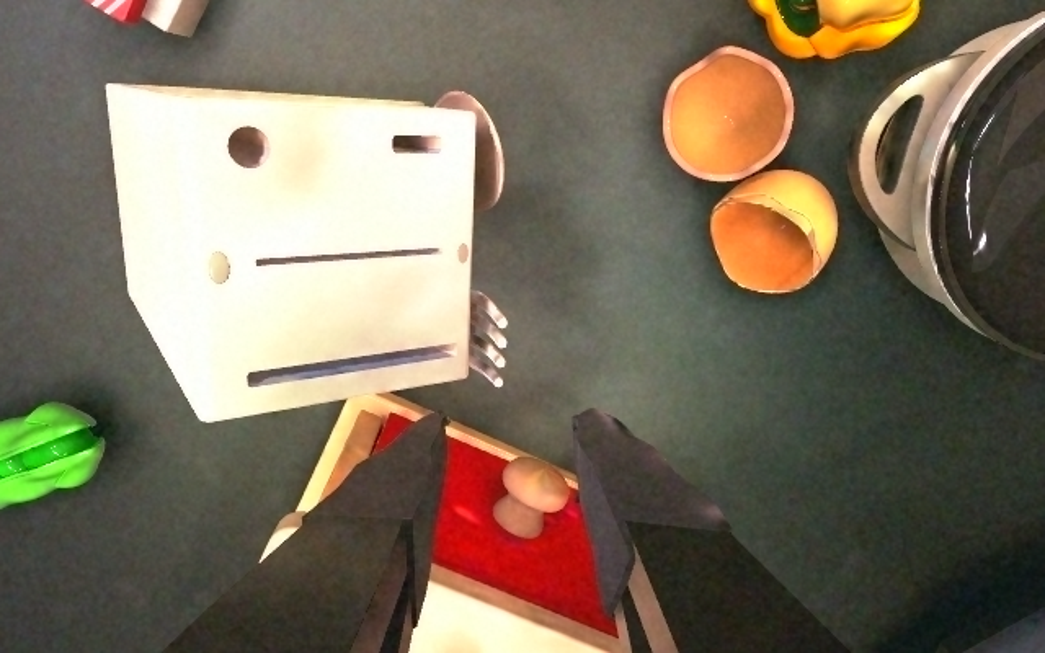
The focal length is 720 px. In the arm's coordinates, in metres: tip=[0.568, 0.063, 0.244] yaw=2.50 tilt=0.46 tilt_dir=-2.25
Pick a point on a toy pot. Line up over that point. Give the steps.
Toy pot: at (920, 103)
Spot straight below the gripper: (510, 246)
Offset right in the image ≈ 0.129 m
Offset up in the image ≈ 0.054 m
Image right, in the arm's axes = (cos(yaw), sin(yaw)) = (cos(2.50), sin(2.50)) = (-0.801, 0.598)
Image up, in the arm's axes = (-sin(yaw), cos(yaw)) = (-0.598, -0.801)
Move = offset right × image right + offset up × image up = 0.129 × (-0.801, 0.598) + 0.054 × (-0.598, -0.801) = (-0.136, 0.034) m
Target = tip + move = (0.568, 0.063) + (-0.136, 0.034) = (0.432, 0.097) m
Distance to move = √((-0.136)² + 0.034²) = 0.140 m
Already lined up (within 0.02 m)? 0.140 ≥ 0.02, so no
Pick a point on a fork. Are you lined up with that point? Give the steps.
Fork: at (490, 327)
Spot straight below the gripper: (510, 246)
Offset right in the image ≈ -0.006 m
Offset up in the image ≈ -0.006 m
Image right, in the arm's axes = (cos(yaw), sin(yaw)) = (cos(2.50), sin(2.50)) = (-0.801, 0.598)
Image up, in the arm's axes = (-sin(yaw), cos(yaw)) = (-0.598, -0.801)
Move = offset right × image right + offset up × image up = -0.006 × (-0.801, 0.598) + (-0.006) × (-0.598, -0.801) = (0.008, 0.001) m
Target = tip + move = (0.568, 0.063) + (0.008, 0.001) = (0.576, 0.064) m
Distance to move = √(0.008² + 0.001²) = 0.008 m
Lined up (within 0.02 m)? 0.008 < 0.02, so yes
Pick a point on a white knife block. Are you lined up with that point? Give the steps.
White knife block: at (338, 297)
Spot straight below the gripper: (510, 246)
Offset right in the image ≈ -0.039 m
Offset up in the image ≈ 0.011 m (measured parallel to the ground, though from here the point appears below the landing spot)
Image right, in the arm's axes = (cos(yaw), sin(yaw)) = (cos(2.50), sin(2.50)) = (-0.801, 0.598)
Image up, in the arm's axes = (-sin(yaw), cos(yaw)) = (-0.598, -0.801)
Move = offset right × image right + offset up × image up = -0.039 × (-0.801, 0.598) + 0.011 × (-0.598, -0.801) = (0.025, -0.032) m
Target = tip + move = (0.568, 0.063) + (0.025, -0.032) = (0.593, 0.031) m
Distance to move = √(0.025² + (-0.032)²) = 0.041 m
Lined up (within 0.02 m)? 0.041 ≥ 0.02, so no
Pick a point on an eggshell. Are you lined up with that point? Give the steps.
Eggshell: at (797, 211)
Spot straight below the gripper: (510, 246)
Offset right in the image ≈ 0.096 m
Offset up in the image ≈ 0.019 m
Image right, in the arm's axes = (cos(yaw), sin(yaw)) = (cos(2.50), sin(2.50)) = (-0.801, 0.598)
Image up, in the arm's axes = (-sin(yaw), cos(yaw)) = (-0.598, -0.801)
Move = offset right × image right + offset up × image up = 0.096 × (-0.801, 0.598) + 0.019 × (-0.598, -0.801) = (-0.088, 0.042) m
Target = tip + move = (0.568, 0.063) + (-0.088, 0.042) = (0.480, 0.105) m
Distance to move = √((-0.088)² + 0.042²) = 0.098 m
Lined up (within 0.02 m)? 0.098 ≥ 0.02, so no
